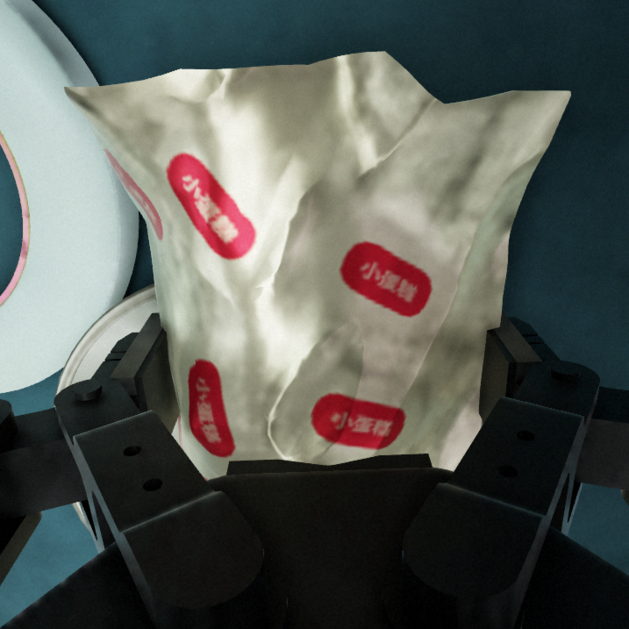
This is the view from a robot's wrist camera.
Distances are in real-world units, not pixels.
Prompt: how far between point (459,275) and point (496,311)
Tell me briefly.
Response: Best guess: 0.016 m.

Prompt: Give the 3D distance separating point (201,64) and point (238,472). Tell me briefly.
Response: Somewhere around 0.105 m.

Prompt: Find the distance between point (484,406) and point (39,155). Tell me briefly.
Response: About 0.126 m apart.

